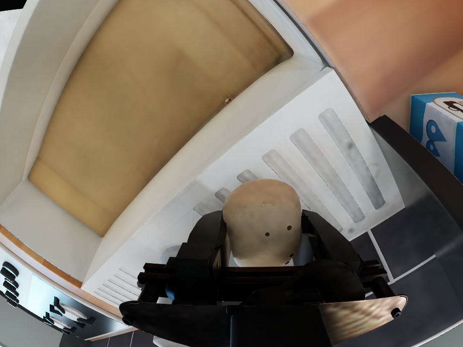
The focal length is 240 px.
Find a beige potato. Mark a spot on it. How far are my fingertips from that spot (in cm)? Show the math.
Where the fingertips would meet: pixel (261, 230), depth ~ 12.3 cm
Beige potato: pixel (262, 242), depth ~ 10.0 cm
Forward = object depth - fingertip depth = 10.0 - 12.3 = -2.3 cm
Right of the fingertips ~ -0.1 cm
Down from the fingertips ~ 0.2 cm
Straight-line distance = sqrt(forward**2 + right**2 + down**2) = sqrt((-2.3)**2 + (-0.1)**2 + 0.2**2) = 2.3 cm
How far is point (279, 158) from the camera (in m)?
0.13
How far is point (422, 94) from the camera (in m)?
0.10
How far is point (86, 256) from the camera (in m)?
0.27
